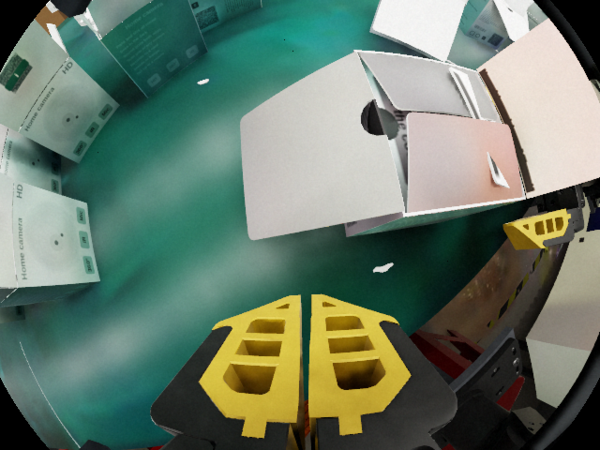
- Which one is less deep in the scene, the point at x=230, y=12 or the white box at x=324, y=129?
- The white box at x=324, y=129, by the look of it.
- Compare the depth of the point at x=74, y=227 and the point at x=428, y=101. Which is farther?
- The point at x=74, y=227, I'd say.
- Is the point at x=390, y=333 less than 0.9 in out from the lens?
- No
